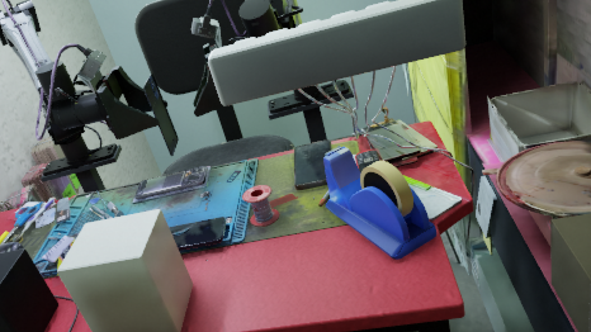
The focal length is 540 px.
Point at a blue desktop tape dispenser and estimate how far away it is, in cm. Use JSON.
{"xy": [395, 227], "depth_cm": 79.9}
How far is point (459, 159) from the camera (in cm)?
135.4
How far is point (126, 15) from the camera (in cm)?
229.9
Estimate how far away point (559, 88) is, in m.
1.166
